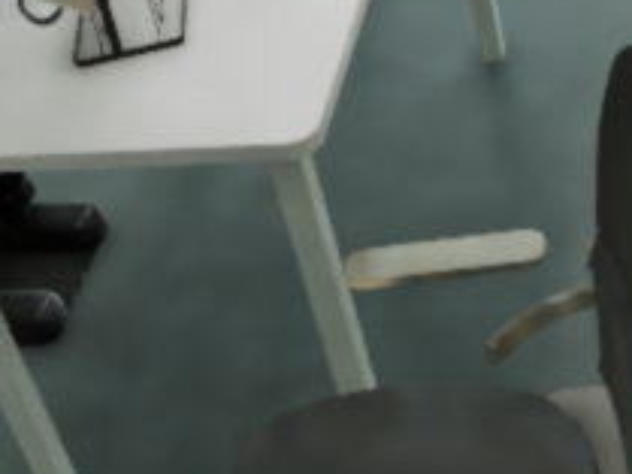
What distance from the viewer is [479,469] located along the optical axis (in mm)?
1822

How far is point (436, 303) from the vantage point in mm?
2686

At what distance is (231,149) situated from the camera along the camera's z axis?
1892 millimetres

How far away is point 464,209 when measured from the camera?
9.331ft

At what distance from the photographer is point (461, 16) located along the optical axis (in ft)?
10.785

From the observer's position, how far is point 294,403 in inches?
101.92

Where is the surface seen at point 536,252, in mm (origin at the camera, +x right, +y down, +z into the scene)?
(247, 17, 1887)

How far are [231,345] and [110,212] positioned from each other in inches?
18.37

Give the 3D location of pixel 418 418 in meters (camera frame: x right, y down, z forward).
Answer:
(0.115, 0.203, 1.899)

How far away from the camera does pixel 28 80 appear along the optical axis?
6.848ft

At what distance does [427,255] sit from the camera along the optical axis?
1923 millimetres

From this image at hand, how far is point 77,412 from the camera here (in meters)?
2.680

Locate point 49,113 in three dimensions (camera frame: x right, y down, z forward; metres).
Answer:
(-0.319, -0.149, 2.020)
